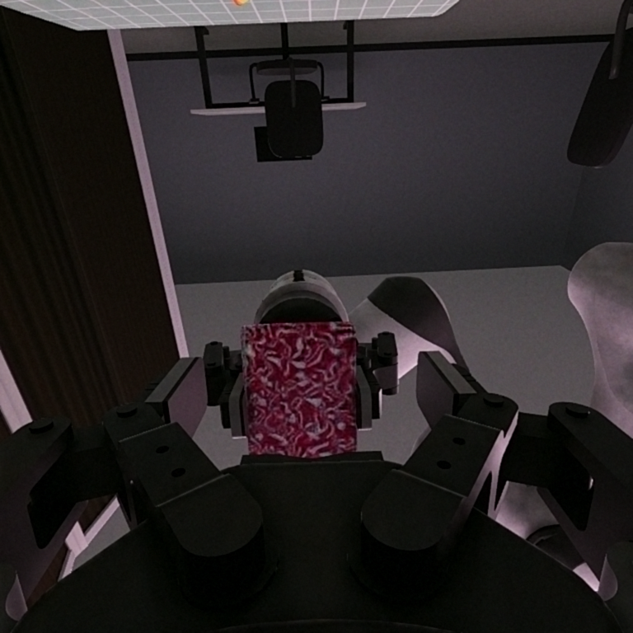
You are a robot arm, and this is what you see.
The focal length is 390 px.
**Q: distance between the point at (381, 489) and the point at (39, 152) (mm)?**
932 millimetres

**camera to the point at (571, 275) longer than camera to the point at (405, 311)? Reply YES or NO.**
YES

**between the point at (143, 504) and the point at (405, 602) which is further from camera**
the point at (143, 504)

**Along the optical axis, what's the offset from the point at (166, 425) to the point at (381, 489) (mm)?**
-24 millimetres

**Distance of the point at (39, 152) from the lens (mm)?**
746 millimetres

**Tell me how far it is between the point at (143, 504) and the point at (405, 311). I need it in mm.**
356 millimetres

